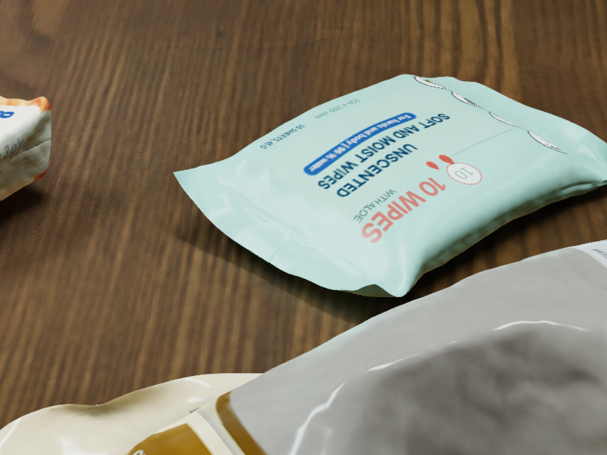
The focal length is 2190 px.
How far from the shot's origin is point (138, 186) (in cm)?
68.1

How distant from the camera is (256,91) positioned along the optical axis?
2.422ft

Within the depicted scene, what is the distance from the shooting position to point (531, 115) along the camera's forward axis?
27.57 inches

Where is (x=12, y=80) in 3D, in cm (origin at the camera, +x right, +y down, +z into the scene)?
(-9.8, -5.0, 74.2)

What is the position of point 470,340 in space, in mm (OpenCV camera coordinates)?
(37, 25, 483)

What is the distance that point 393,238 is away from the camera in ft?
2.038

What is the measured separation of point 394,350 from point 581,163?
20.8cm

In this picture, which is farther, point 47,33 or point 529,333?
point 47,33

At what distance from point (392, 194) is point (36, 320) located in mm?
108

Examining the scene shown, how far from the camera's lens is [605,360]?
486 millimetres

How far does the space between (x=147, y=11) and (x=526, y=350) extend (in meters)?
0.339

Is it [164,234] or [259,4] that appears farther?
[259,4]

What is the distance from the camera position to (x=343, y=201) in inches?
24.92

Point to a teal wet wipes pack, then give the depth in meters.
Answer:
[347, 198], 0.634 meters

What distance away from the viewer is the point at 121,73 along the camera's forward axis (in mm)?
748

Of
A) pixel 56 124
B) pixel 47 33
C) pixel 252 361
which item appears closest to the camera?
pixel 252 361

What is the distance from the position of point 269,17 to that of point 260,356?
218 millimetres

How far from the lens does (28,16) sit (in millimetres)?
785
